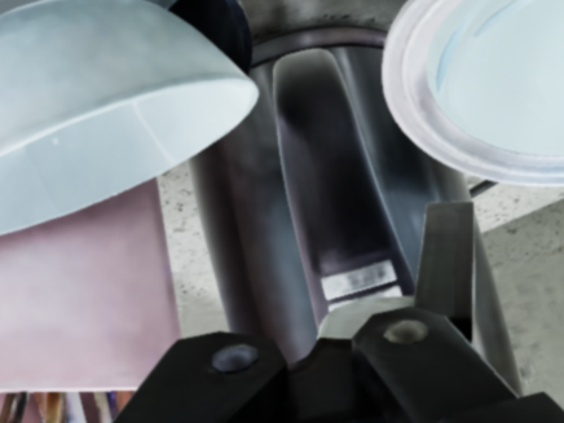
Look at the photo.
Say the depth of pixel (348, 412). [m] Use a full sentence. Pixel (348, 412) is at a depth of 0.118 m.
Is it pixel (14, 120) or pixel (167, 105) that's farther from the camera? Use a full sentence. Of pixel (14, 120) and pixel (167, 105), the one with the larger depth is pixel (167, 105).
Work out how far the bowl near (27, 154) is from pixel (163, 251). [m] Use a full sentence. In the real scene, the bowl near (27, 154) and pixel (163, 251) are separated by 0.088 m, point to point.
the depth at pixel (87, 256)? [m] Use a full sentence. The picture puts pixel (87, 256) at a depth of 0.535 m.
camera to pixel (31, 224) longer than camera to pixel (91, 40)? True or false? True
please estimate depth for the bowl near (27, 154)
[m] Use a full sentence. From the viewpoint of this photo, the bowl near (27, 154) is 0.509 m away.
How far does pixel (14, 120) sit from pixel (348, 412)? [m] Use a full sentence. In the real scene, pixel (348, 412) and pixel (14, 120) are separated by 0.290 m, point to point.
